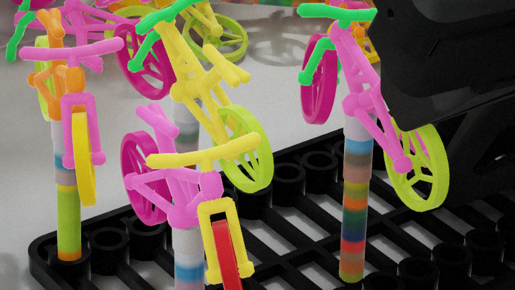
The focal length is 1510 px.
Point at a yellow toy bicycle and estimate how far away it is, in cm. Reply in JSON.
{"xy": [167, 40], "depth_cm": 47.5}
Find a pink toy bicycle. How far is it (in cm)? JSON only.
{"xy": [192, 221], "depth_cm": 41.2}
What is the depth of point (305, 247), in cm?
50.4
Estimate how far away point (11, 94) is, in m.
0.598
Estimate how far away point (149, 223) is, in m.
0.438
